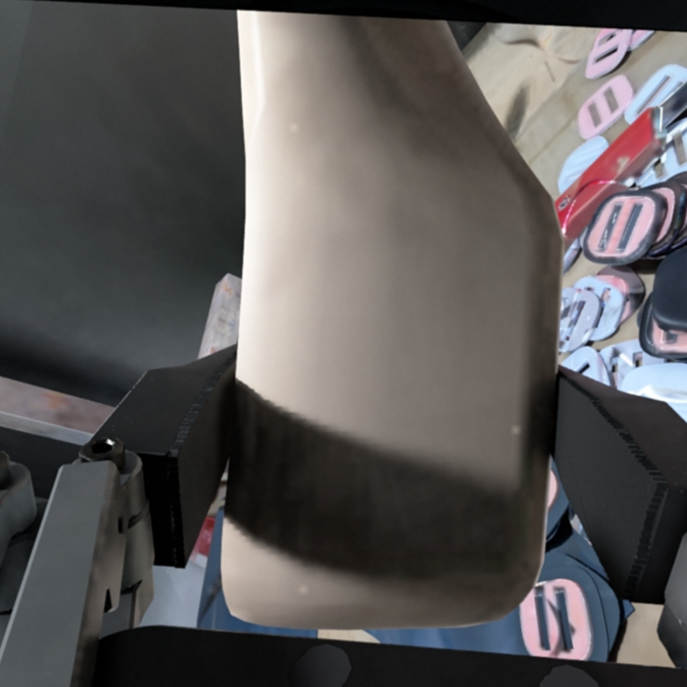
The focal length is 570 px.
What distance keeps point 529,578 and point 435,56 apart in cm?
10.2

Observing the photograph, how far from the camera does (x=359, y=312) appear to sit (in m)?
0.100

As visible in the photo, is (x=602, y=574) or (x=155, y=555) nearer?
(x=155, y=555)

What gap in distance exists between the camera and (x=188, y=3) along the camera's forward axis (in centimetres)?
1.5

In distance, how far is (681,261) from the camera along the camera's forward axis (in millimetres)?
288

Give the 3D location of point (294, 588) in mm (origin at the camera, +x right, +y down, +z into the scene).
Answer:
(-9, 45, 105)

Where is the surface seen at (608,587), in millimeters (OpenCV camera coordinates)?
(132, 121, 290)

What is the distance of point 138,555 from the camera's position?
74 mm

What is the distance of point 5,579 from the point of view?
6.8cm

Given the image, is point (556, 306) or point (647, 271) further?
point (647, 271)

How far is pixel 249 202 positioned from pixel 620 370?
28.5cm

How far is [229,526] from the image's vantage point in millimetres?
105

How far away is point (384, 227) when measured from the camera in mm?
100

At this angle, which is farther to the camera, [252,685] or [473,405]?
[473,405]

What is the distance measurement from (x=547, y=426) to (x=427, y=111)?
6.4 centimetres

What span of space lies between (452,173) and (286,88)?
0.108 ft

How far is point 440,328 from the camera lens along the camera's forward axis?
0.105 m

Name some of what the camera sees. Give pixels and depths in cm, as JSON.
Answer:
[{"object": "black rimmed pink buckle", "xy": [668, 236], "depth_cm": 30.2}, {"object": "red utility knife", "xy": [639, 150], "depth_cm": 35.2}]
